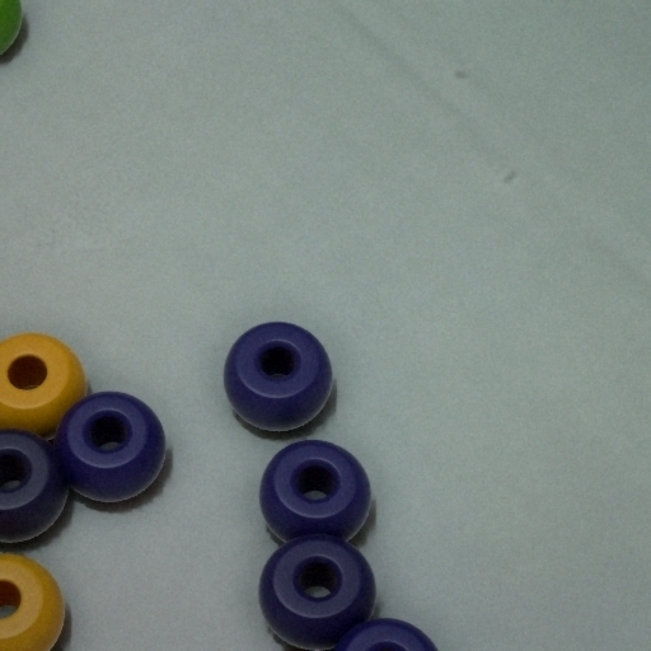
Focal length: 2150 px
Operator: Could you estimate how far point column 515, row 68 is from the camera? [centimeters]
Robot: 67 centimetres or so.
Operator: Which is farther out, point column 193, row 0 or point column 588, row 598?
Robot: Point column 193, row 0, I'd say.
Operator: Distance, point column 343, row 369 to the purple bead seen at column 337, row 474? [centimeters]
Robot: It's about 5 centimetres.
